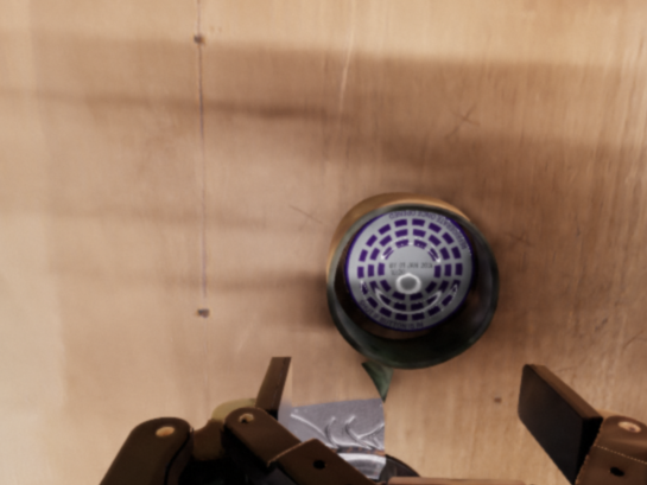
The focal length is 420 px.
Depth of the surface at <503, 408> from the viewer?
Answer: 23.0 centimeters
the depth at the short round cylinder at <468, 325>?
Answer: 20.8 centimeters
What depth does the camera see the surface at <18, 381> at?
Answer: 23.6 centimeters
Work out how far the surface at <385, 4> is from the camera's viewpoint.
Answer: 20.0 centimeters
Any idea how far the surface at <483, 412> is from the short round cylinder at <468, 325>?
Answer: 6.1 centimeters
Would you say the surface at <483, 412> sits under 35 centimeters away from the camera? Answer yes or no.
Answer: Yes
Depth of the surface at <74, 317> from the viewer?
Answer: 22.9 centimeters
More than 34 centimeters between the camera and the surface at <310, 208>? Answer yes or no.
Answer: No
